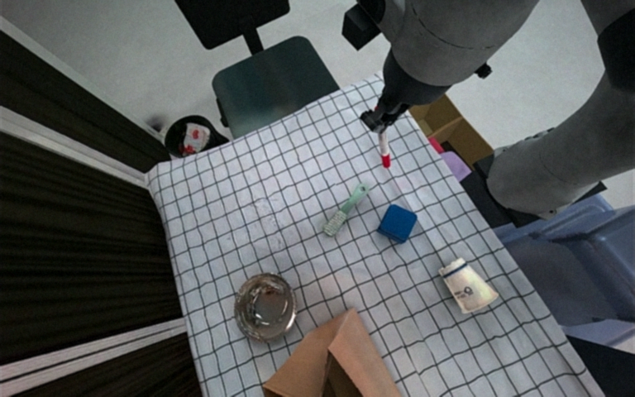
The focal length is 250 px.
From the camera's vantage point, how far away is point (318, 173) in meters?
0.636

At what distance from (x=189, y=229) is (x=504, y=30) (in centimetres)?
67.7

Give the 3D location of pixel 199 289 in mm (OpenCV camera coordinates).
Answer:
(-280, 215, 585)

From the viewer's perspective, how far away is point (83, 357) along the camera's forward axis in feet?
1.874

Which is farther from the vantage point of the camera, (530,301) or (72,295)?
(72,295)

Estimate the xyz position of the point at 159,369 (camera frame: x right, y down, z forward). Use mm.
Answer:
(-474, 511, 737)

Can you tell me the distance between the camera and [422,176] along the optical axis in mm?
603

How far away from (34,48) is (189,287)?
924mm

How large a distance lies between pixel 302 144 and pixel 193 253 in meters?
0.393

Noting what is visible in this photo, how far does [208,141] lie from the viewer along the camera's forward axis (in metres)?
1.184

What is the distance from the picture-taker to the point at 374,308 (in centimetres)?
53.1

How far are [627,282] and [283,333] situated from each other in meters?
0.686

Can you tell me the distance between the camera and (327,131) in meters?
0.668

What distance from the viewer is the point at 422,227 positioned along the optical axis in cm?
55.6

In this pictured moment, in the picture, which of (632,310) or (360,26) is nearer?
(360,26)

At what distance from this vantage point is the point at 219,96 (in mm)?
1048

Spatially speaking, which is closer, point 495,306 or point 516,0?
point 516,0
